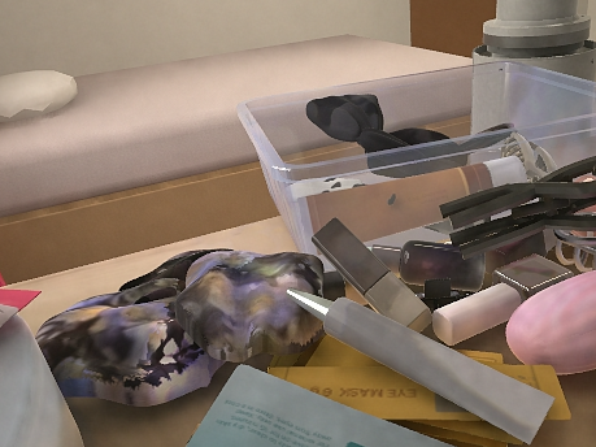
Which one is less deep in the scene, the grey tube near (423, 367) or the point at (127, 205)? The grey tube near (423, 367).
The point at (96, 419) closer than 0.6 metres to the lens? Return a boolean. True
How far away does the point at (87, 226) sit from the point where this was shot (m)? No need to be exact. 1.83 metres.
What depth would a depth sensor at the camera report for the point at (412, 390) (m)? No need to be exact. 0.23 metres.
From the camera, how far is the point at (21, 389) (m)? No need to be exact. 0.20 metres.
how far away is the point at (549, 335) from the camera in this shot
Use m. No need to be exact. 0.24 metres.
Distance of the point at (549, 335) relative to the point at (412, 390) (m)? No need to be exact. 0.06 metres.
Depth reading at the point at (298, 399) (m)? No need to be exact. 0.22 metres.
